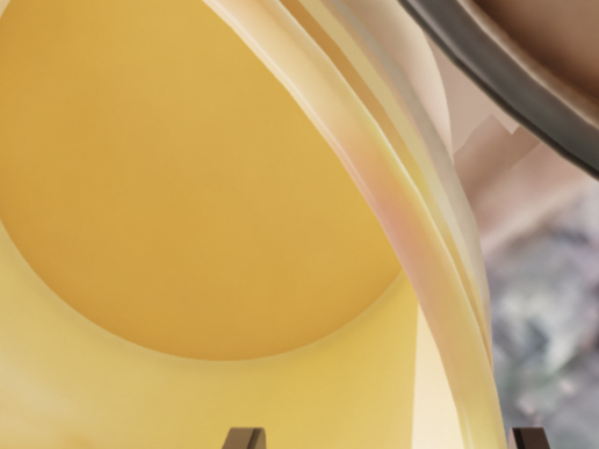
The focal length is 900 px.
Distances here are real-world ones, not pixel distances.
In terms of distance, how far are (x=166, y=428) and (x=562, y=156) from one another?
0.401 m

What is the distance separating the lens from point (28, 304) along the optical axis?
1.872ft

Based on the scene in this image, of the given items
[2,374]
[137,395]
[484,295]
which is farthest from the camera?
[137,395]

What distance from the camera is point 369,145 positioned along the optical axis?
148 millimetres

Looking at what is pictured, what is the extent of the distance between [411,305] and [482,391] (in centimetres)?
33.5

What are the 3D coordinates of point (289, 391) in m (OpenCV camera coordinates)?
(-0.006, 0.099, 0.535)

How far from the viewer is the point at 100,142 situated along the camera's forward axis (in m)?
0.559

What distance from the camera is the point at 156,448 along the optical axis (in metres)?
0.501

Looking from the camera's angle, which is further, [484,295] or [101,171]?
[101,171]

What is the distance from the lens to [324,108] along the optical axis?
14.7cm

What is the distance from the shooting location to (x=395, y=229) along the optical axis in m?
0.151

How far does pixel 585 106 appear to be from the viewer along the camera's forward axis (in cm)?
18.5

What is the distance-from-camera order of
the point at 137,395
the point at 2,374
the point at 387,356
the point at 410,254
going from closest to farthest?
the point at 410,254 < the point at 387,356 < the point at 2,374 < the point at 137,395

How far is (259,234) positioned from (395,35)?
24.4 cm

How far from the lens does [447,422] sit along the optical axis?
286 mm

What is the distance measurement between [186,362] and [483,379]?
452 millimetres

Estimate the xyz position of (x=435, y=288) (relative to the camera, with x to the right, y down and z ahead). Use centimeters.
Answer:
(2.4, 1.1, 15.3)

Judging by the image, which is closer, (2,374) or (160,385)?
(2,374)

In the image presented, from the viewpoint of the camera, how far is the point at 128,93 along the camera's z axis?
0.549m

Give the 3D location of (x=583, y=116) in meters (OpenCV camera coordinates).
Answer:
(0.053, -0.020, 0.164)

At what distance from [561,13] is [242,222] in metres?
0.369

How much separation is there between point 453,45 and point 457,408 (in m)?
0.065
